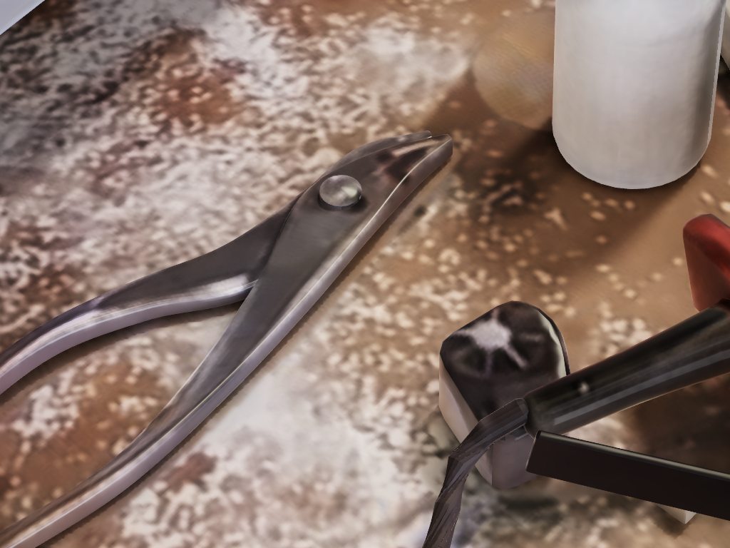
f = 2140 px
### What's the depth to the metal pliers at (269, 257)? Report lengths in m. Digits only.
0.64

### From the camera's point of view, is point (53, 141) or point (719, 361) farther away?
point (53, 141)

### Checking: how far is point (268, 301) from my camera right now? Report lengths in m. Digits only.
0.63

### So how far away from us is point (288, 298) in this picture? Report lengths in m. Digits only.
0.63

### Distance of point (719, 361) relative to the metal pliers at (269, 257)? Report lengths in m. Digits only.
0.14

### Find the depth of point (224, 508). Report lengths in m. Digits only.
0.59

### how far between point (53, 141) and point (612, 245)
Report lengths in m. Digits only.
0.18

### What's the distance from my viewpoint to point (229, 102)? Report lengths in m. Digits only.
0.69

